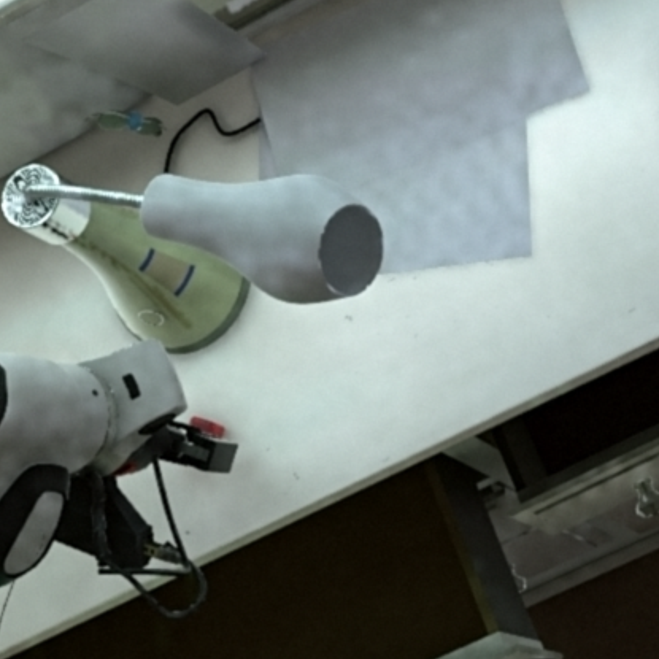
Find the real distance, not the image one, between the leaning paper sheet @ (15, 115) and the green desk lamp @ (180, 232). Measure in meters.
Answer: About 0.44 m
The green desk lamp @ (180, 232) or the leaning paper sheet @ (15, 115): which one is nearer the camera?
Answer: The green desk lamp
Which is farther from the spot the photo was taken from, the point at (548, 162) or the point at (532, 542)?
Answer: The point at (532, 542)
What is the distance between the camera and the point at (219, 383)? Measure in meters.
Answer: About 1.64 m
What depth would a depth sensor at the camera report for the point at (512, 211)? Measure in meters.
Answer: About 1.57 m
